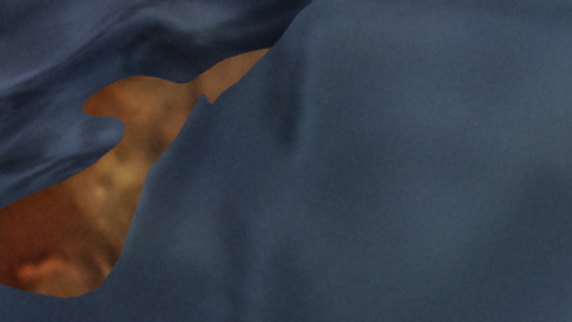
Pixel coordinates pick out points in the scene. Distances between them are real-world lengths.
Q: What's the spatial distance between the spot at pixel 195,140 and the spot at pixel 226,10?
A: Roughly 5.9 cm.
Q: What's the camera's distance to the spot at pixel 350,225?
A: Depth: 30.3 cm.
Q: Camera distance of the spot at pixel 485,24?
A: The depth is 30.3 cm.
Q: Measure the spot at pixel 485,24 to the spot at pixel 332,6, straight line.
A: About 5.3 cm, straight-line.
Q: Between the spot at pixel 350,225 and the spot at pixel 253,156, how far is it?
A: Around 4.2 cm, point to point.
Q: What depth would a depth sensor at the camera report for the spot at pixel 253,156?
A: It's 30.2 cm away.
